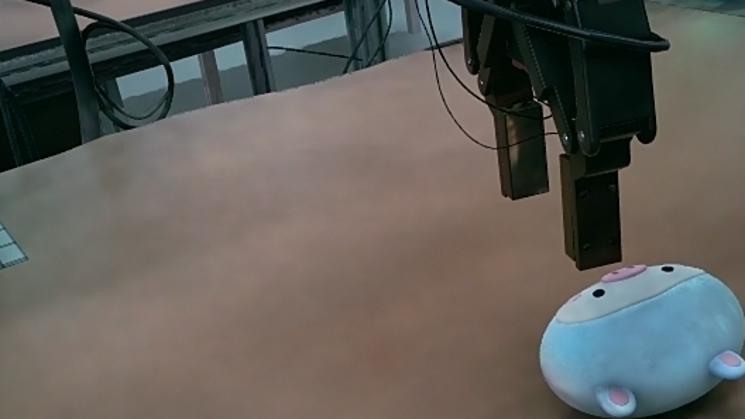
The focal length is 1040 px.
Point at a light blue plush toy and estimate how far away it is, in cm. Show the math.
Position in the image: (666, 361)
Edge pixels: (543, 373), (742, 307)
Size in pixels = √((742 - 543)² + (373 - 307)²) = 210 px
Actual size ≈ 10.6 cm
Depth = focal length × actual size / size in pixels = 1040 × 10.6 / 210 = 52.5 cm
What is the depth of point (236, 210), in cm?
87.4
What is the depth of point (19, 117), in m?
1.511
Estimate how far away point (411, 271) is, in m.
0.730
